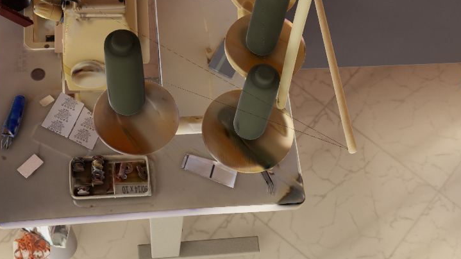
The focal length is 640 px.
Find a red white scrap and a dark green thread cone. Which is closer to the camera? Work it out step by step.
Red white scrap: pixel (24, 241), depth ≈ 151.2 cm
Dark green thread cone: pixel (122, 47), depth ≈ 80.5 cm
Comparison: 80.5 < 151.2
Answer: dark green thread cone
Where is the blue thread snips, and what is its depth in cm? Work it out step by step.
Pixel: (9, 131)
Opposite edges: (1, 149), (23, 96)
Apparent size = √((23 − 1)² + (149 − 96)²) = 57 px
Physical size ≈ 10.7 cm
Distance = focal length × physical size / apparent size = 640 × 10.7 / 57 = 120.1 cm
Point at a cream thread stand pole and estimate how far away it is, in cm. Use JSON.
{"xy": [283, 95], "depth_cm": 95.9}
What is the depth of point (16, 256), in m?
1.509
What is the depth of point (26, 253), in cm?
151.0
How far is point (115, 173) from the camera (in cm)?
115.6
